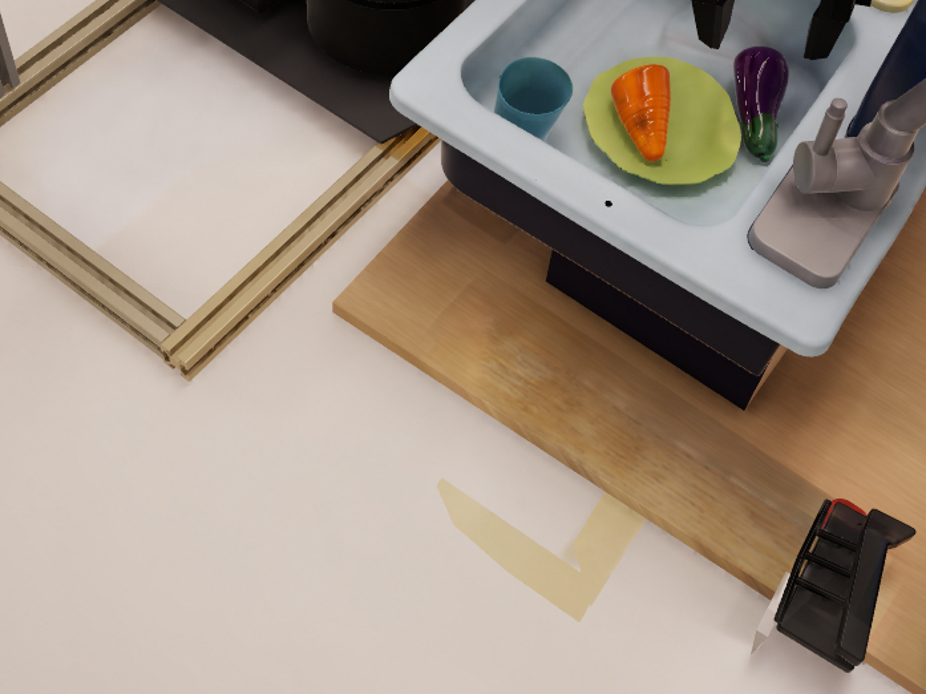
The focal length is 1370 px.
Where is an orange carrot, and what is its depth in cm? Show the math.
Location: (643, 111)
Edges: (641, 66), (641, 152)
Span in pixels = 152 - 66 = 86 px
Actual span ≈ 4.5 cm
Distance from the camera = focal length · actual span / span in pixels = 1370 · 4.5 / 86 = 71.7 cm
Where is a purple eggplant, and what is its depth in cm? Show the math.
Location: (751, 67)
Edges: (761, 46), (761, 160)
Span in pixels = 160 - 46 = 114 px
Actual span ≈ 6.4 cm
Distance from the camera = focal length · actual span / span in pixels = 1370 · 6.4 / 114 = 76.9 cm
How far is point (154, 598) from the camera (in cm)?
68.2
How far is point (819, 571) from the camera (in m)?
0.664
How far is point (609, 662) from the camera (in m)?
0.672
